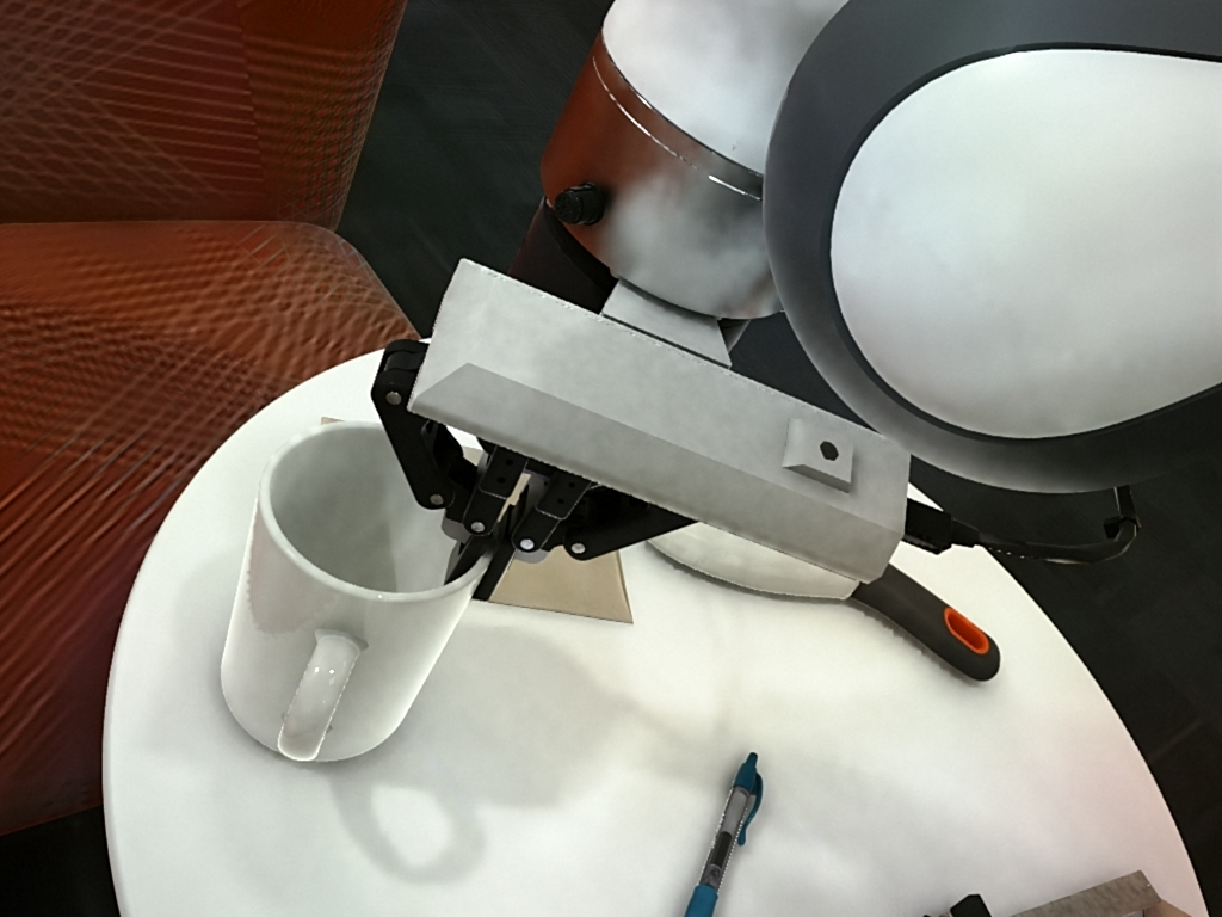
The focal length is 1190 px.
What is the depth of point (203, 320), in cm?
106.5
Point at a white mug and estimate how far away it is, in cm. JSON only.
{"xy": [335, 631], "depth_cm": 43.3}
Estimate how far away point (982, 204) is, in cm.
18.7
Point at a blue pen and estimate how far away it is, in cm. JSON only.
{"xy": [742, 779], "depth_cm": 58.7}
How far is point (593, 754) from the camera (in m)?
0.571
